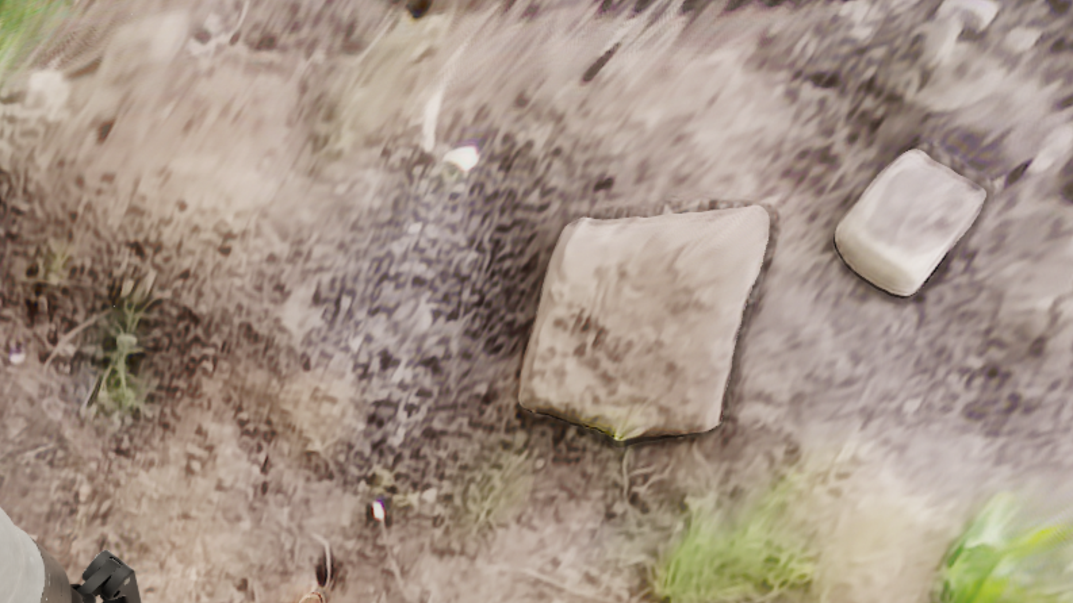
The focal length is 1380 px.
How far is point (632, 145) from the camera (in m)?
1.530
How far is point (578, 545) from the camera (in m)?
1.341
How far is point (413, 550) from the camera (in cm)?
133.7
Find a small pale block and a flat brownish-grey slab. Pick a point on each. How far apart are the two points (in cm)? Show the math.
Small pale block: pixel (870, 237), depth ≈ 143.0 cm
Flat brownish-grey slab: pixel (660, 279), depth ≈ 138.7 cm
Gap in the image plane ≈ 22.0 cm
Depth gap = 143.0 - 138.7 = 4.3 cm
Straight-line distance = sqrt(gap in the image plane^2 + depth gap^2) = sqrt(22.0^2 + 4.3^2) = 22.4 cm
